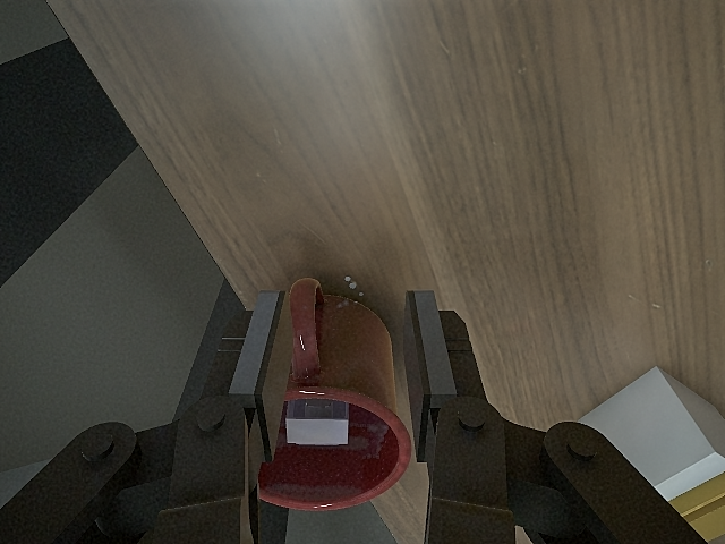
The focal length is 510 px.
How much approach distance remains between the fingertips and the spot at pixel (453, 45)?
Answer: 136 millimetres.
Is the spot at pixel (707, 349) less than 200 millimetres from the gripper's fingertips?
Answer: Nope.
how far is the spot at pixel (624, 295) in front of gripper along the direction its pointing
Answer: 136 millimetres.
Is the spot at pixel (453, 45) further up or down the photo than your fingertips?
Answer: Up.
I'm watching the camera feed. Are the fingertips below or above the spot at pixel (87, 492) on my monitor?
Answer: Above.
